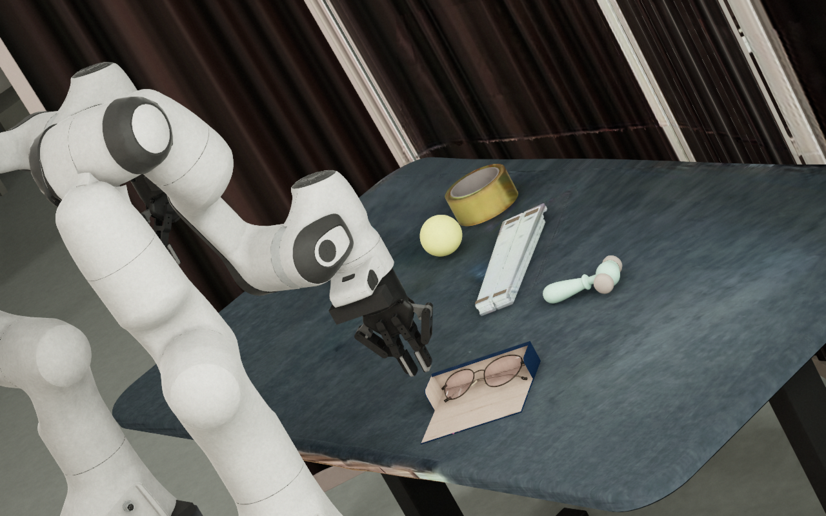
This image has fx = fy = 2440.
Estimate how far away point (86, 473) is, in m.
3.727
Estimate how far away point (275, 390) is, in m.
4.051
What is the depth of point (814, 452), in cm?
353.2
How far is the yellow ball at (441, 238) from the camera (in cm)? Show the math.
Actual span ≈ 7.2 cm
Opposite edges: (441, 214), (441, 256)
Span in pixels = 256 - 214 = 42 px
Distance from the camera = focal length * actual span / span in pixels = 2440 * 7.2 / 42 = 418.3 cm
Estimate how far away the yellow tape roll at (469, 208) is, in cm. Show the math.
Actual span ≈ 11.7 cm
Opposite edges: (452, 210), (510, 179)
Span in pixels = sqrt((510 - 452)^2 + (210 - 179)^2) = 66 px
Distance from the camera = focal length * actual span / span in pixels = 2440 * 11.7 / 66 = 432.5 cm
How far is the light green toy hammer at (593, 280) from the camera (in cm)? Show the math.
Actual span ≈ 12.6 cm
Opposite edges: (549, 303), (622, 267)
Span in pixels = sqrt((622 - 549)^2 + (303 - 267)^2) = 81 px
Distance from the camera = focal length * actual span / span in pixels = 2440 * 12.6 / 81 = 379.6 cm
